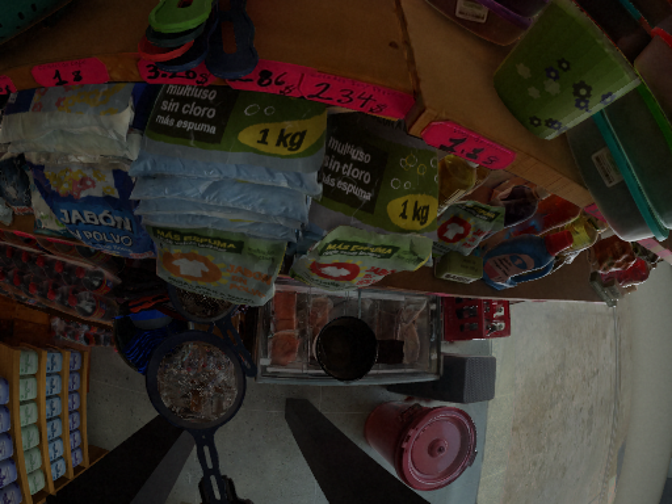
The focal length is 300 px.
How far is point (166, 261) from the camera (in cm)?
33.7
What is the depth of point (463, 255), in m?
0.515
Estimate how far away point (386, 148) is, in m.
0.329
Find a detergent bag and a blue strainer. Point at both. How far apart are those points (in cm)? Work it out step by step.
Detergent bag: pixel (348, 271), depth ≈ 35.6 cm
Blue strainer: pixel (206, 431), depth ≈ 32.6 cm
Offset in the image plane ≈ 29.1 cm
Depth offset = 35.6 - 32.6 = 3.0 cm
Straight-line distance = sqrt(offset in the image plane^2 + depth offset^2) = sqrt(29.1^2 + 3.0^2) = 29.3 cm
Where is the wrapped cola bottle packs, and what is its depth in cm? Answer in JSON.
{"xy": [89, 301], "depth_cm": 54.6}
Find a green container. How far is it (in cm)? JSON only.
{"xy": [529, 85], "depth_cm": 13.7}
